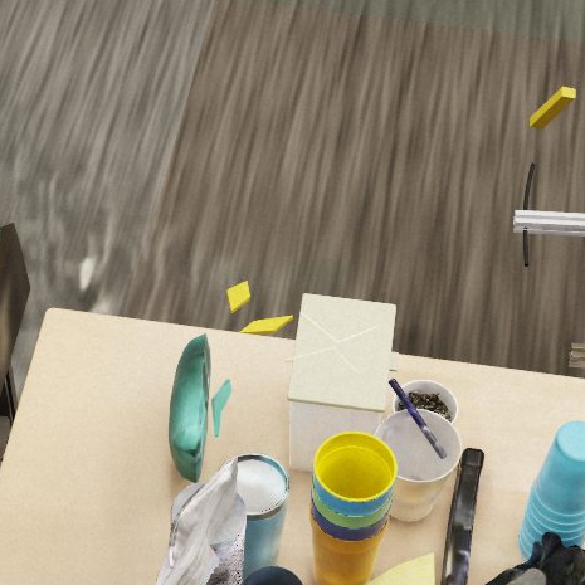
Would you say the light blue cup seen at <579, 449> sits under 10 ft away from the camera? Return a boolean.

true

Compute the depth of the off-white container seen at <346, 399> in camera coordinates. (Unit: feet)

around 6.5 ft

I want to know how far the whitish cup seen at <415, 454> is from the off-white container seen at <346, 399>. (Unit: feet)

around 0.5 ft

In three-dimensional space, how far apart are the surface at <293, 520> and the teal container seen at <191, 388> in feet?

around 0.7 ft

